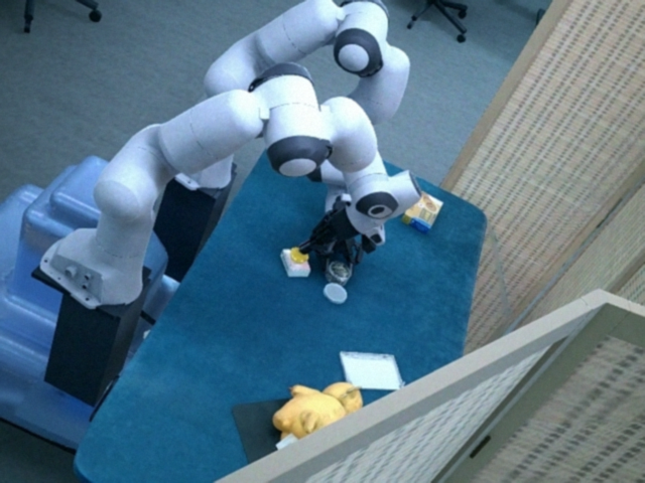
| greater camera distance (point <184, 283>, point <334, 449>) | point <184, 283> |
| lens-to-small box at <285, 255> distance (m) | 2.0 |
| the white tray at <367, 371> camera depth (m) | 1.9 |
